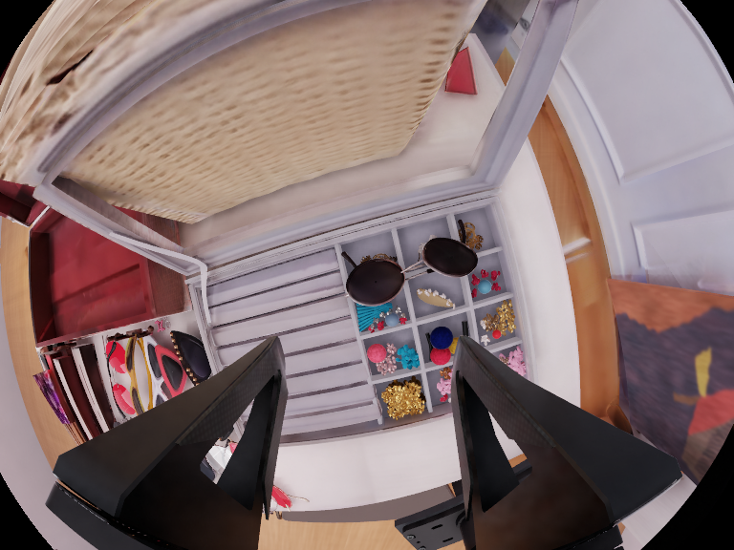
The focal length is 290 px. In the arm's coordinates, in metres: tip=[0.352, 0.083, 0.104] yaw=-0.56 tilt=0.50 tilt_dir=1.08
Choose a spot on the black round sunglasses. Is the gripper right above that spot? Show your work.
Black round sunglasses: pixel (390, 276)
Where the gripper would land: (374, 304)
Offset right in the image ≈ 0.013 m
Offset up in the image ≈ 0.025 m
Image right, in the arm's axes = (cos(yaw), sin(yaw)) = (cos(-0.56), sin(-0.56)) = (0.847, -0.531)
Image up, in the arm's axes = (-sin(yaw), cos(yaw)) = (0.531, 0.847)
Move = offset right × image right + offset up × image up = 0.013 × (0.847, -0.531) + 0.025 × (0.531, 0.847) = (0.024, 0.014) m
Target = tip + move = (0.352, 0.083) + (0.024, 0.014) = (0.376, 0.097) m
Length of the move = √(0.024² + 0.014²) = 0.028 m
Lined up (within 0.02 m)? 0.028 ≥ 0.02, so no
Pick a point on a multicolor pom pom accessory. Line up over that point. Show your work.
Multicolor pom pom accessory: pixel (436, 340)
Where the gripper would land: (374, 304)
Offset right in the image ≈ 0.055 m
Offset up in the image ≈ -0.035 m
Image right, in the arm's axes = (cos(yaw), sin(yaw)) = (cos(-0.56), sin(-0.56)) = (0.847, -0.531)
Image up, in the arm's axes = (-sin(yaw), cos(yaw)) = (0.531, 0.847)
Move = offset right × image right + offset up × image up = 0.055 × (0.847, -0.531) + (-0.035) × (0.531, 0.847) = (0.028, -0.059) m
Target = tip + move = (0.352, 0.083) + (0.028, -0.059) = (0.380, 0.024) m
Length of the move = √(0.028² + (-0.059)²) = 0.065 m
Lined up before the move (within 0.02 m)? 0.065 ≥ 0.02, so no
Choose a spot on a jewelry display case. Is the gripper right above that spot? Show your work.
Jewelry display case: pixel (311, 147)
Where the gripper would land: (374, 304)
Offset right in the image ≈ -0.037 m
Offset up in the image ≈ 0.103 m
Image right, in the arm's axes = (cos(yaw), sin(yaw)) = (cos(-0.56), sin(-0.56)) = (0.847, -0.531)
Image up, in the arm's axes = (-sin(yaw), cos(yaw)) = (0.531, 0.847)
Move = offset right × image right + offset up × image up = -0.037 × (0.847, -0.531) + 0.103 × (0.531, 0.847) = (0.023, 0.107) m
Target = tip + move = (0.352, 0.083) + (0.023, 0.107) = (0.375, 0.190) m
Length of the move = √(0.023² + 0.107²) = 0.109 m
Lined up (within 0.02 m)? 0.109 ≥ 0.02, so no
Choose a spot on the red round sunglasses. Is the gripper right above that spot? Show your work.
Red round sunglasses: pixel (117, 363)
Where the gripper would land: (374, 304)
Offset right in the image ≈ -0.372 m
Offset up in the image ≈ -0.102 m
Image right, in the arm's axes = (cos(yaw), sin(yaw)) = (cos(-0.56), sin(-0.56)) = (0.847, -0.531)
Image up, in the arm's axes = (-sin(yaw), cos(yaw)) = (0.531, 0.847)
Move = offset right × image right + offset up × image up = -0.372 × (0.847, -0.531) + (-0.102) × (0.531, 0.847) = (-0.369, 0.111) m
Target = tip + move = (0.352, 0.083) + (-0.369, 0.111) = (-0.017, 0.194) m
Length of the move = √((-0.369)² + 0.111²) = 0.385 m
Lined up (within 0.02 m)? 0.385 ≥ 0.02, so no
